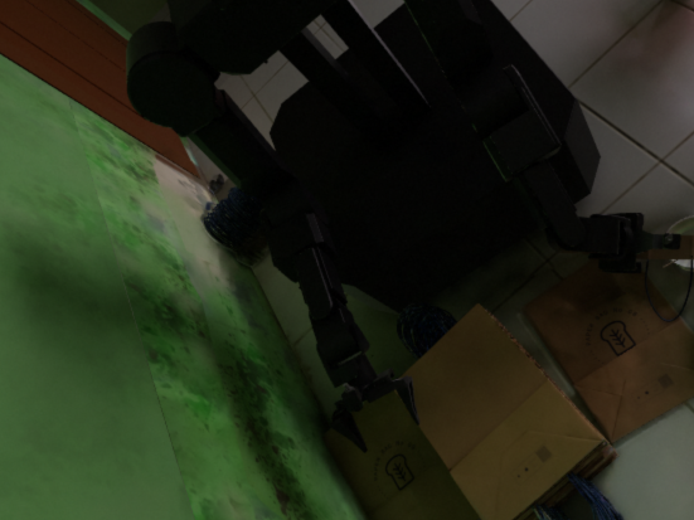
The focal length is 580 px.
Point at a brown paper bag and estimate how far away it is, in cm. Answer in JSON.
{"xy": [626, 333], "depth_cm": 109.7}
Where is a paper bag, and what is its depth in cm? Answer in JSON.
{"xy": [551, 447], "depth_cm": 93.6}
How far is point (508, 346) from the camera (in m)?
1.030
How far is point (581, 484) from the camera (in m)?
0.917
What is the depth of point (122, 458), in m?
0.783
